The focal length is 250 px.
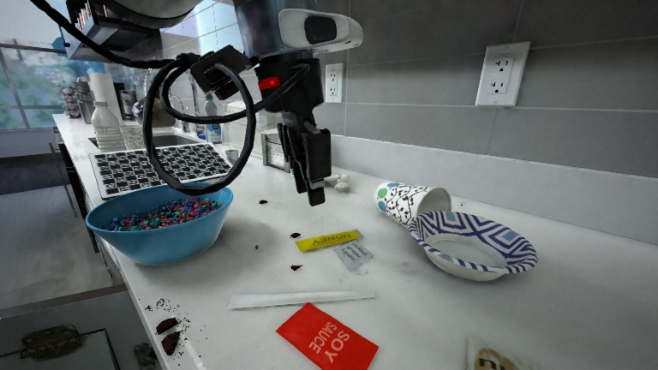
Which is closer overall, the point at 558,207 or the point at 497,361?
the point at 497,361

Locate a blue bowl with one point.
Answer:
[158,246]

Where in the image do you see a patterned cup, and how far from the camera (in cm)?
(401, 198), 40.6 cm

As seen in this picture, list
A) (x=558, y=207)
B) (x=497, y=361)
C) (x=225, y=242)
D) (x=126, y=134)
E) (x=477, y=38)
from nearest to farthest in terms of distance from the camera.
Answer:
1. (x=497, y=361)
2. (x=225, y=242)
3. (x=558, y=207)
4. (x=477, y=38)
5. (x=126, y=134)

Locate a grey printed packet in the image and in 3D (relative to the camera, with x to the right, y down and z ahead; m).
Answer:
[347, 254], at (0.026, 0.099, 0.348)

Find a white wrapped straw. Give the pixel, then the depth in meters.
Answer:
[278,297], 0.266 meters

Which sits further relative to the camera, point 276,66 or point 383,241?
point 383,241

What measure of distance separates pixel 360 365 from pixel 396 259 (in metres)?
0.163

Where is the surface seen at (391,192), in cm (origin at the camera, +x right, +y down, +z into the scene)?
(11.0, 1.3, 43.3)

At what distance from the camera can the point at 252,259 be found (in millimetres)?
339

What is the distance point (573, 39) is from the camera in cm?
41.2

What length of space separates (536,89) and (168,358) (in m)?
0.664

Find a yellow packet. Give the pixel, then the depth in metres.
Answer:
(311, 244), 0.364 metres

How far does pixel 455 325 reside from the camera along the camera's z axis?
0.244 m

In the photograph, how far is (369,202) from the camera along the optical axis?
53.5cm

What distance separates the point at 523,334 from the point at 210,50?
1521 mm

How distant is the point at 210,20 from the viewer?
1175 mm

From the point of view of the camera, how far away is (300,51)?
26.0cm

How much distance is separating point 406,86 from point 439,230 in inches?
15.41

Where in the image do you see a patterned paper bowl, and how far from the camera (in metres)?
[462,242], 0.385 metres

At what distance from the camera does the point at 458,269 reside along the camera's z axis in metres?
0.298

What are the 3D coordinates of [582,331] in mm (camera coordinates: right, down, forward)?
(248, 143, 240)

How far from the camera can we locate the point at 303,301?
0.872ft
